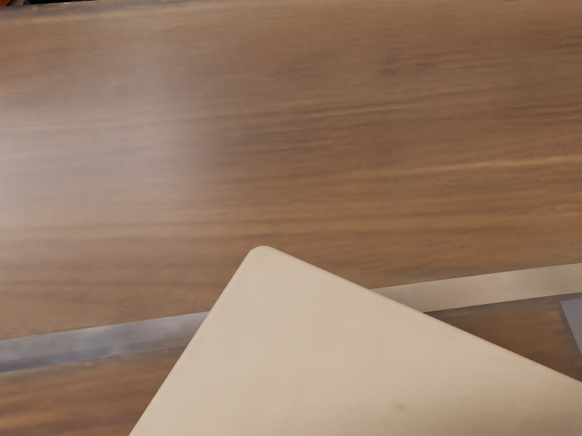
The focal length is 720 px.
Estimate, in the real 3D scene, the distance from pixel (x=174, y=184) to pixel (x=546, y=66). Reply in plain English.
That's roughly 25.1 cm.
Please determine how far apart pixel (x=477, y=34) and pixel (x=579, y=352) are. Reply in plain English.
They're about 23.3 cm apart.
Which is closer to where the photo was taken from, pixel (x=174, y=184) or pixel (x=477, y=34)? Reply in plain English.
The closer one is pixel (x=174, y=184).
depth from camera for pixel (x=69, y=156)
Reply in plain English.
It's roughly 41.9 cm from the lens.
Say the depth of pixel (x=579, y=352). Reply in plain English.
Estimated at 34.5 cm.
I'd like to know the distance between pixel (x=69, y=156) and pixel (x=363, y=300). Reply in plain English.
roughly 24.5 cm
